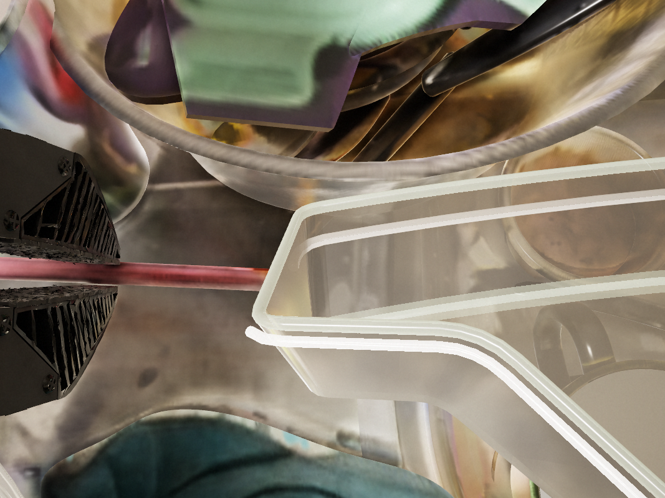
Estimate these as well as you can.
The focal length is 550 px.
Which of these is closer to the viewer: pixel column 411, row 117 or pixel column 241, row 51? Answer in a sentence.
Pixel column 241, row 51 is nearer.
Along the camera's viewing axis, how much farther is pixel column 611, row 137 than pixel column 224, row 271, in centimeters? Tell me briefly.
Something like 12.1 cm.
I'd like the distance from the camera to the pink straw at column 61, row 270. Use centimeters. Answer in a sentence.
I'd estimate 18.7 cm.
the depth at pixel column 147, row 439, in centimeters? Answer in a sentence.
The camera is 19.1 cm from pixel column 147, row 439.
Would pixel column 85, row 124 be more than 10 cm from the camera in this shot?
Yes
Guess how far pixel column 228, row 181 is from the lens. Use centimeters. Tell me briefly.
23.0 cm or so.
